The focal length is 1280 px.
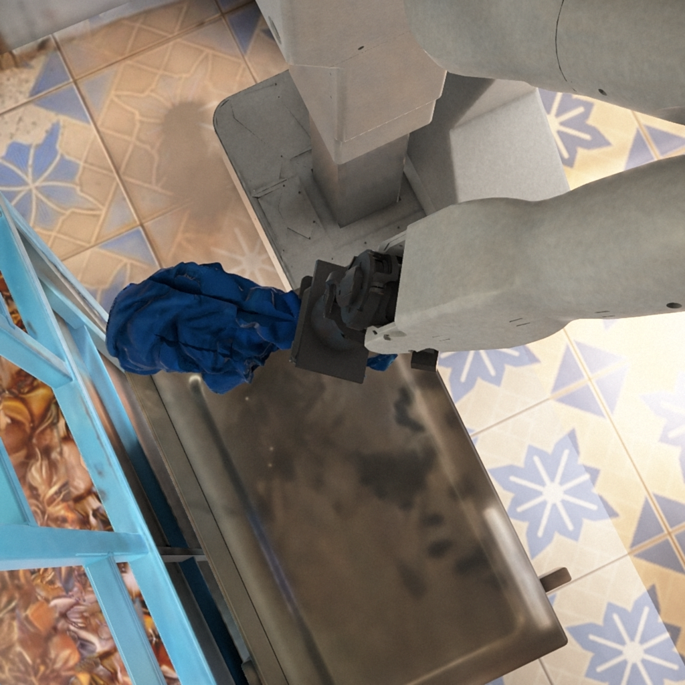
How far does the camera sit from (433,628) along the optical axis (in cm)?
131.3

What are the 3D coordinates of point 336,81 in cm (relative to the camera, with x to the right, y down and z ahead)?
(-0.7, -30.6, 149.7)

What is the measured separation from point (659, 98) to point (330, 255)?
1411 millimetres

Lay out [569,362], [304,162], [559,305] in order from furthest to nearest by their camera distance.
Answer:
[569,362] > [304,162] > [559,305]

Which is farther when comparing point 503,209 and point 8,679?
point 8,679

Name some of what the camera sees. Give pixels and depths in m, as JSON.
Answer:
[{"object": "blue cloth", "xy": [214, 329], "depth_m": 1.227}]

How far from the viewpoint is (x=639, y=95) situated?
2.951 feet

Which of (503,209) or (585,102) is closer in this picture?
(503,209)

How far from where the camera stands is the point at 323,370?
3.795 ft

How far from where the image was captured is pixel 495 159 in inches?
82.99

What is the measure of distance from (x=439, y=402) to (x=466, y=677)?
28.3cm

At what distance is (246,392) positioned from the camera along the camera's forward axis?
1353 mm

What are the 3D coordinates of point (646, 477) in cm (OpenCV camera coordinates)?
(58.3, 25.8, 244.8)

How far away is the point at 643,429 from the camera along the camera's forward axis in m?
2.46

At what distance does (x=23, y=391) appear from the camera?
1294 millimetres

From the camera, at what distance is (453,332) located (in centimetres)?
98.5

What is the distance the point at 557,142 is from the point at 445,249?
5.458 ft

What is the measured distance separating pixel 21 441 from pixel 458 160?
1.04m
